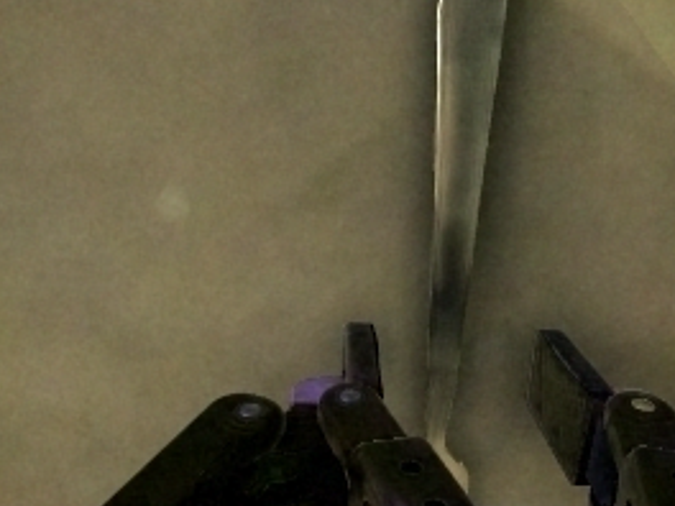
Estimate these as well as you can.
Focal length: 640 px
Q: pointing at the fork: required horizontal and vertical move
Tell me briefly.
A: I'd say 0.0 centimeters to the right and 6.1 centimeters up.
Q: tell me up or down in the wrist image to point at the spot at pixel (328, 134)
Tell me briefly.
A: The answer is up.
Q: How far is the fork from me, looking through this camera? Tell me briefly.
A: It's about 15.5 centimeters away.
Q: how far ahead along the gripper direction is the spot at pixel (328, 134)
Tell me briefly.
A: About 1.4 centimeters.
